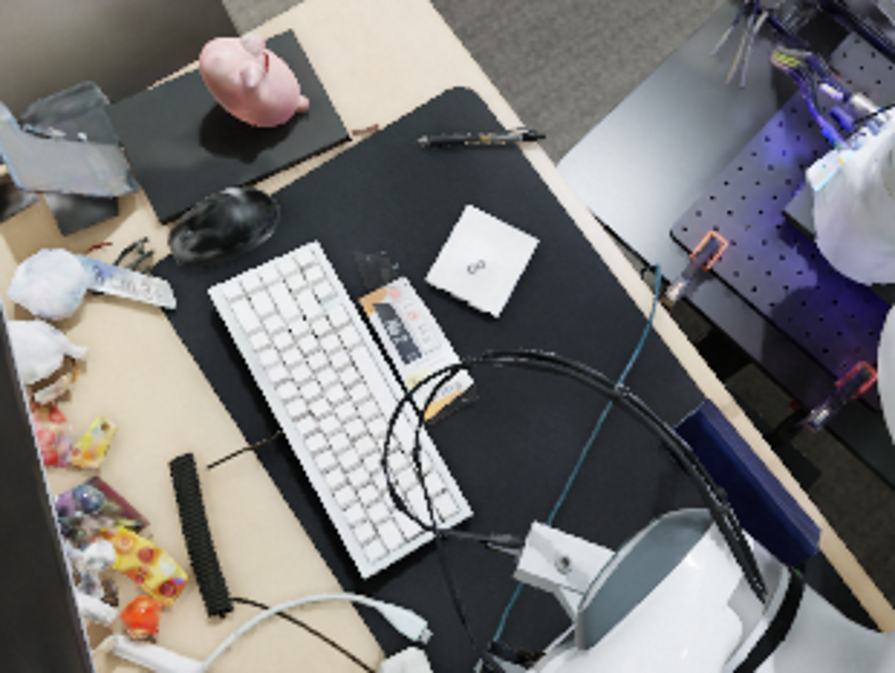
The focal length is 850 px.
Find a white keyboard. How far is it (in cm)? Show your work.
Location: (324, 423)
Edge pixels: (264, 266), (417, 548)
Size in the image = √((417 − 264)² + (548 − 266)²) = 321 px
True size ≈ 31.5 cm
Distance = focal length × true size ÷ size in the image = 850 × 31.5 ÷ 321 = 83.4 cm
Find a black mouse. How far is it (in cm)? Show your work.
Location: (215, 232)
Edge pixels: (170, 253), (273, 201)
Size in the image = √((273 − 170)² + (253 − 201)²) = 115 px
True size ≈ 11.4 cm
Distance = focal length × true size ÷ size in the image = 850 × 11.4 ÷ 115 = 84.3 cm
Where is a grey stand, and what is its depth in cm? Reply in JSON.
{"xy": [53, 137], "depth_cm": 82.5}
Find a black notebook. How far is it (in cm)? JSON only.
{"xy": [189, 134], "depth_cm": 89.9}
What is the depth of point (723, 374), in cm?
137.9
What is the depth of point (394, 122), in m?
0.931
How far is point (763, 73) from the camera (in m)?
1.021
